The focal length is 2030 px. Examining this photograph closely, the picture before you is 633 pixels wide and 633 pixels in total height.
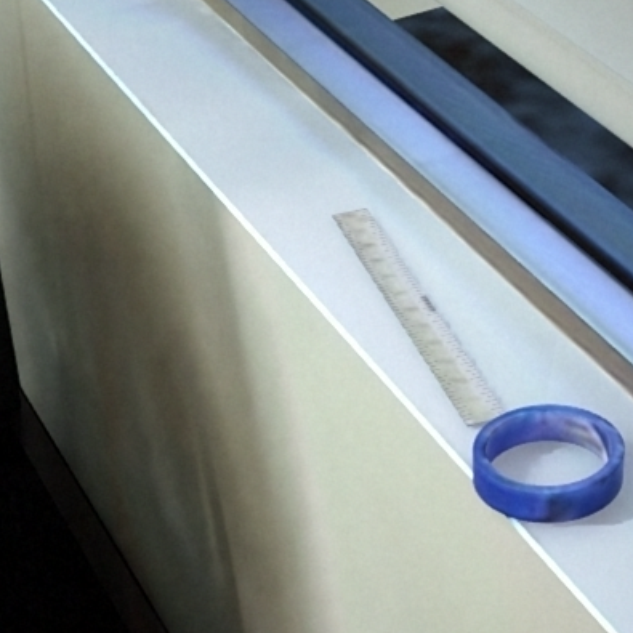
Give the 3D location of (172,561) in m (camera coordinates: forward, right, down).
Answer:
(2.200, -0.157, 0.267)

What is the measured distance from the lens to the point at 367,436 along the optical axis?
1.49m

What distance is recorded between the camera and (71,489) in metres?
2.61

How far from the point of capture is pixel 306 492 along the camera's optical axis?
1670 millimetres

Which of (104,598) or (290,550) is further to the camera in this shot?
(104,598)

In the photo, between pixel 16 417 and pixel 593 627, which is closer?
pixel 593 627

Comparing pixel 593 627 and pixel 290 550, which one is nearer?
pixel 593 627

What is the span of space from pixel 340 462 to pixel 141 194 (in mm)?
439

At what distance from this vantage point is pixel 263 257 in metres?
1.60

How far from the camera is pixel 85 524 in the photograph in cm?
258.2

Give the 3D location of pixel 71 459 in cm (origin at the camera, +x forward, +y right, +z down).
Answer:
(257.1, -31.2, 18.1)

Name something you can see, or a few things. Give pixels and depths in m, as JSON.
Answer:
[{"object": "blue tape roll", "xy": [596, 435], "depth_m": 1.323}, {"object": "ruler", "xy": [372, 249], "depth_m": 1.571}]

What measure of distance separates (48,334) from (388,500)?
42.19 inches

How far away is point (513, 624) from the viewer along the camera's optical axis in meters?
1.33

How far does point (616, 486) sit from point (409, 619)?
0.29 metres

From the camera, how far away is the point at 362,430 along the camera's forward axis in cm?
149.8

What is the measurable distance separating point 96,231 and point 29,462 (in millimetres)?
820

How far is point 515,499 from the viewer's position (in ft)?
4.17
